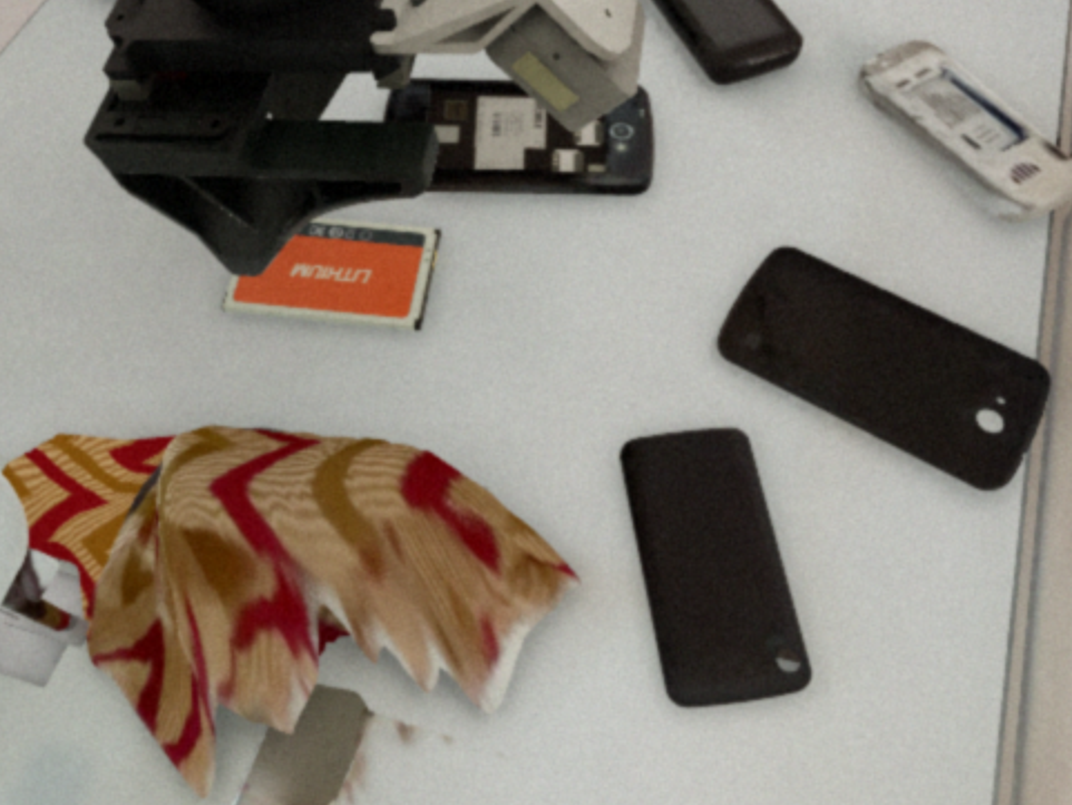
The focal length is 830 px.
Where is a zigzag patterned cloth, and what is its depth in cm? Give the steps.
Position in the image: (241, 518)
Edge pixels: (89, 628), (503, 505)
Size in pixels = sqrt((503 - 89)**2 + (628 - 505)**2) = 432 px
Physical size ~ 15.5 cm
Depth = focal length * physical size / size in pixels = 830 * 15.5 / 432 = 29.8 cm
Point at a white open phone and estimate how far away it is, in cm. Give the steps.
Position in the image: (966, 117)
Edge pixels: (878, 55), (1055, 207)
Size in pixels = sqrt((1055 - 878)**2 + (207 - 55)**2) = 233 px
Physical size ~ 12.0 cm
Depth = focal length * physical size / size in pixels = 830 * 12.0 / 233 = 42.7 cm
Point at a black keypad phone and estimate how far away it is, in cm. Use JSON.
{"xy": [712, 10], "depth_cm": 43.6}
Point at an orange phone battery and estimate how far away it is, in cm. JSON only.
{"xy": [344, 255], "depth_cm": 37.5}
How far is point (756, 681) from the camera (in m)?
0.294
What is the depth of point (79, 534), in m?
0.316
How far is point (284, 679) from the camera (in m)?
0.272
